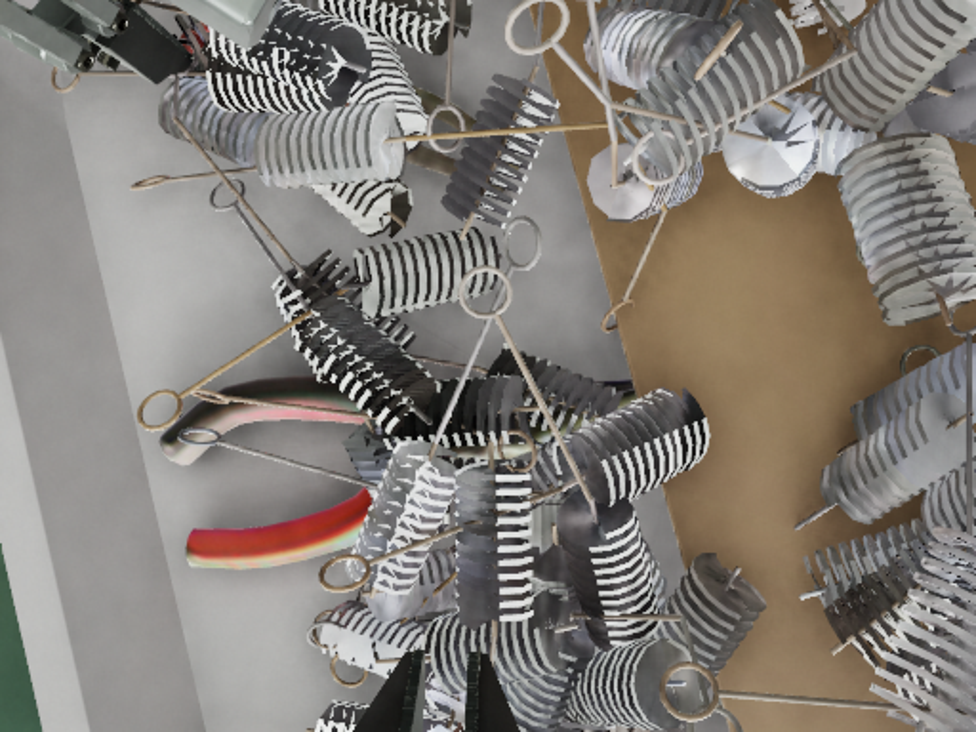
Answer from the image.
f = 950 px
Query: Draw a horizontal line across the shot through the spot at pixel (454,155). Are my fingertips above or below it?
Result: In the shot, the fingertips are below the spot at pixel (454,155).
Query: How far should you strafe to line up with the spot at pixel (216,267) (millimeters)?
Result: It's 83 millimeters left.
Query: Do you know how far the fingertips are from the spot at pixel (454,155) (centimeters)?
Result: About 19.9 centimeters straight-line.
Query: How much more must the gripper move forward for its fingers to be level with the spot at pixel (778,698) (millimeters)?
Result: Close to 30 millimeters.
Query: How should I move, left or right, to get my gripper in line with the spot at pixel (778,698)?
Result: Hmm, right.
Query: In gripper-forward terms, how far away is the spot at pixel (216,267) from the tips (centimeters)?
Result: Still 17.9 centimeters.
